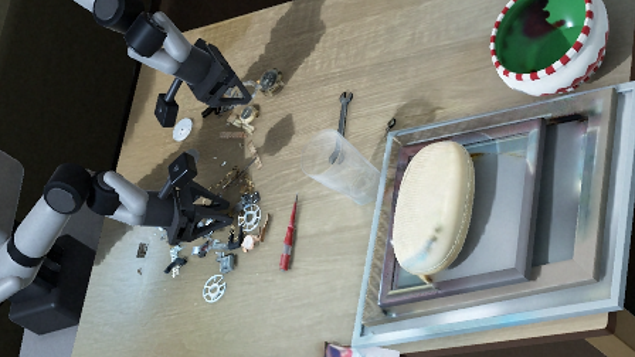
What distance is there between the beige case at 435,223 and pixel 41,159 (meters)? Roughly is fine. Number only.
1.4
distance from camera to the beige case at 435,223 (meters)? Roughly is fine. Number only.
2.3
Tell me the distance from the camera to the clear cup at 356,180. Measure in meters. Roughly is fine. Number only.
2.5
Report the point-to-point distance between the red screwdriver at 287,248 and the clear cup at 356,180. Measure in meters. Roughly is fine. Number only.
0.2
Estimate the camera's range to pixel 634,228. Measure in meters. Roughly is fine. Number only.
2.7
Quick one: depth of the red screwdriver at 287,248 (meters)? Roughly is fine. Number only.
2.6
